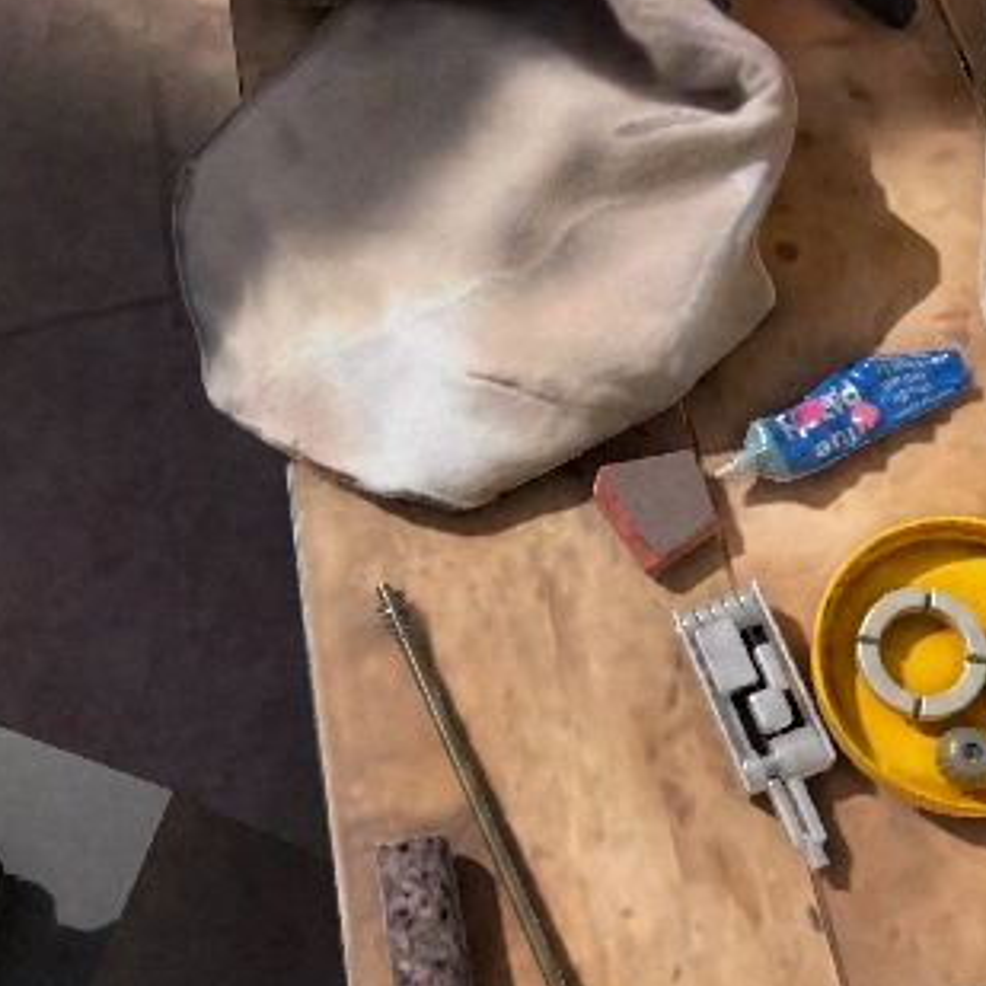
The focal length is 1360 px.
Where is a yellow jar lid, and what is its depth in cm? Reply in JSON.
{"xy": [895, 748], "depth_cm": 42.3}
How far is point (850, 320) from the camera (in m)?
0.491
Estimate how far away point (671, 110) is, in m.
0.463
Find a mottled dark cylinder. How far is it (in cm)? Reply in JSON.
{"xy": [406, 895], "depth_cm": 40.3}
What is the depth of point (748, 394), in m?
0.483
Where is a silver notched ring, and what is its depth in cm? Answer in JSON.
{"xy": [891, 607], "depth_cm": 43.1}
